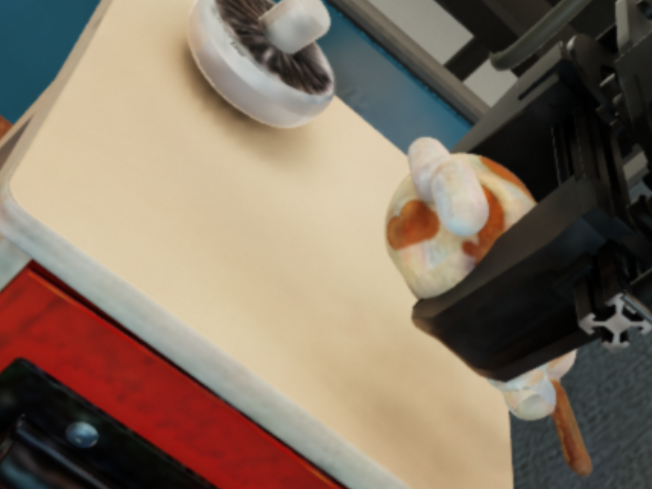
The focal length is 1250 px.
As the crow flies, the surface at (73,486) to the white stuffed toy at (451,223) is 111 mm.
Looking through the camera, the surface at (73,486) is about 292 mm away.
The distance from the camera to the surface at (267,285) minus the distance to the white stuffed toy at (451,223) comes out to 50 mm.
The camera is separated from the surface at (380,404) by 303 mm.
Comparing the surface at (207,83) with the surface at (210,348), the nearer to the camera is the surface at (210,348).
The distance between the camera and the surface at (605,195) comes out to 241 mm.
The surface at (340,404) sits 290 mm from the camera.
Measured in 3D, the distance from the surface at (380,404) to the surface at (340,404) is 17 mm.
